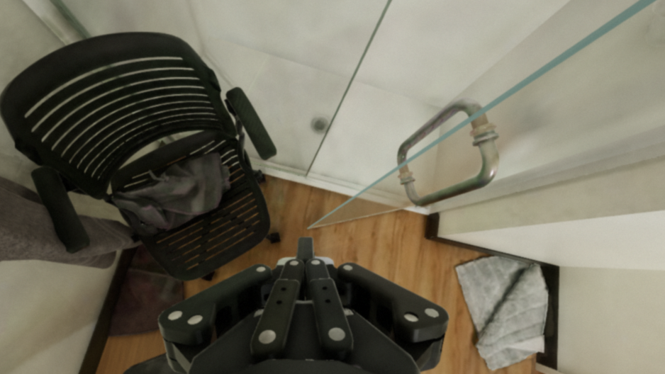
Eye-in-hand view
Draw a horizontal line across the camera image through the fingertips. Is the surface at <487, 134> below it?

no

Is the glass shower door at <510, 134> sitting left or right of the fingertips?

right

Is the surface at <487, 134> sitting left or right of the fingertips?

right

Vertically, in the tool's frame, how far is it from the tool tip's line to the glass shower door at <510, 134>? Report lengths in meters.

up 0.076

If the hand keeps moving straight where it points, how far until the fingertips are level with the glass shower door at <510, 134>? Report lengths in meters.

0.223

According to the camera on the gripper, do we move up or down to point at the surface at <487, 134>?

up

